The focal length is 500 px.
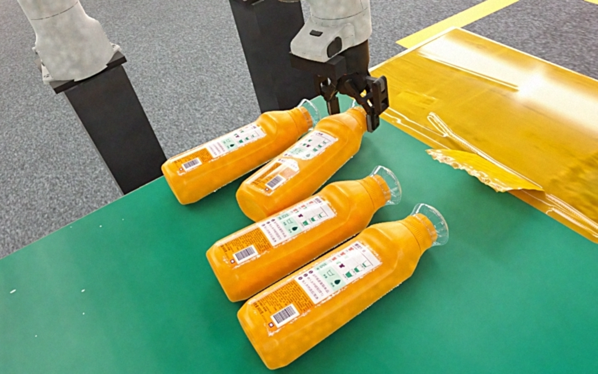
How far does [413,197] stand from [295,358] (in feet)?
1.027

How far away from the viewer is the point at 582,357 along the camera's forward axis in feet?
1.767

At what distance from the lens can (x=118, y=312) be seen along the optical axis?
2.304 ft

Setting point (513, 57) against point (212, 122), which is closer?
point (513, 57)

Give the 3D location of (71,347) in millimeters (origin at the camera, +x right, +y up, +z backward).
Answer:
(-309, -218, -673)

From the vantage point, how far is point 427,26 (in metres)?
2.611

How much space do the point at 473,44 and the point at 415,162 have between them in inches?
15.14

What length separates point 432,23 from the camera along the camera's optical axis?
2619mm

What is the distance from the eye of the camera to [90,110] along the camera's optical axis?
1140 millimetres

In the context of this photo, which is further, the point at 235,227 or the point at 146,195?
the point at 146,195

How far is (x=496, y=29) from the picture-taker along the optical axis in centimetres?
245.3

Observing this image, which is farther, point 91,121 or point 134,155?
point 134,155

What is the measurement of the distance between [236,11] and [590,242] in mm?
1057

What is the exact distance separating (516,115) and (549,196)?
0.194m

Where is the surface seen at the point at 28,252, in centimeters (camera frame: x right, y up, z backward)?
(-45.4, -10.9, -83.1)

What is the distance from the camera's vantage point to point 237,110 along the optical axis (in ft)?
7.708

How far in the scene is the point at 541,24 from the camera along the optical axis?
2.411 m
